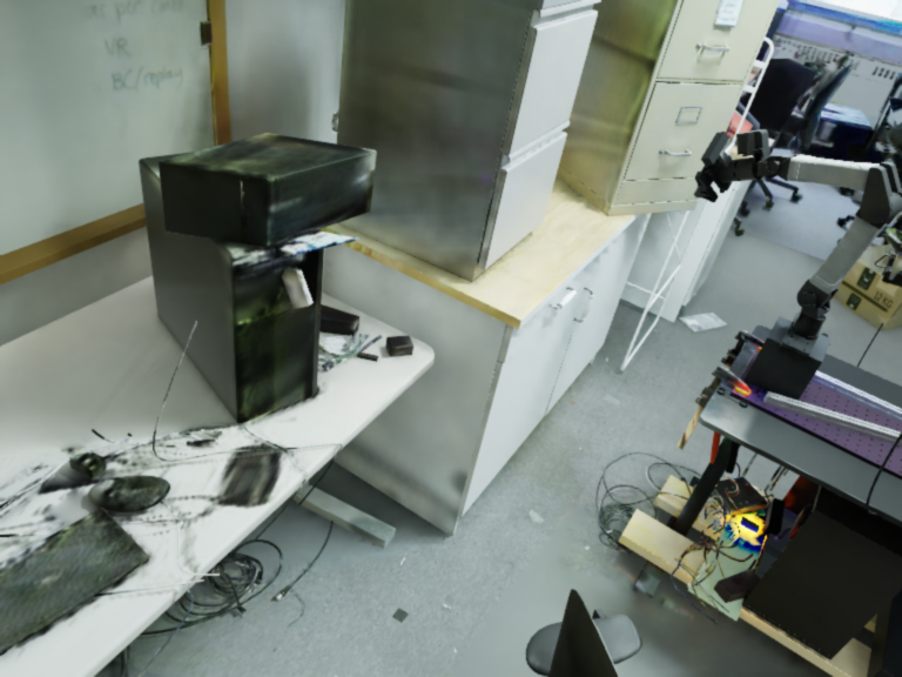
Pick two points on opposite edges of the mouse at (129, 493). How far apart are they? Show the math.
True size ≈ 6.9 cm
Opposite edges: (129, 476), (129, 512)
Apparent size = 512 − 476 = 36 px
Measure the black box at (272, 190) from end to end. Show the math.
True size ≈ 40.6 cm
Opposite edges: (159, 178), (370, 201)
Apparent size = √((370 − 159)² + (201 − 178)²) = 212 px
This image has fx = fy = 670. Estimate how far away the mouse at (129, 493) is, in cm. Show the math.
Depth = focal length × true size / apparent size = 670 × 6.9 / 36 = 128.4 cm
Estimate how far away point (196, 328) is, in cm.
147.2
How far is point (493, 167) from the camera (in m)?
1.545
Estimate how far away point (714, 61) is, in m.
1.973
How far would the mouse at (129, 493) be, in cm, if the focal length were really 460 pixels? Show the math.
Depth = focal length × true size / apparent size = 460 × 6.9 / 36 = 88.2 cm
